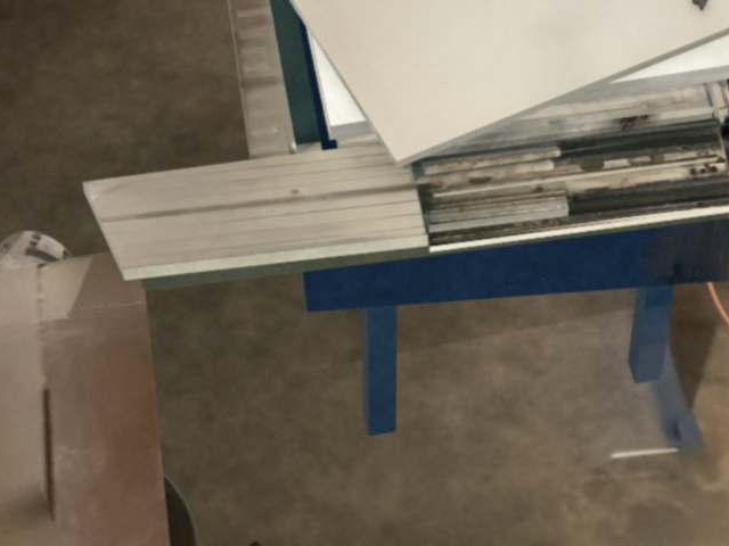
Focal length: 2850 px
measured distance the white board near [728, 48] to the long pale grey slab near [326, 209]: 0.72 meters
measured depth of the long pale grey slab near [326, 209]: 4.45 meters
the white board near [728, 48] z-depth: 4.62 meters
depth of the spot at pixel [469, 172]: 4.54 meters
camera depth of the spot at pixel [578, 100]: 4.60 meters
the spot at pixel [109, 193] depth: 4.48 meters
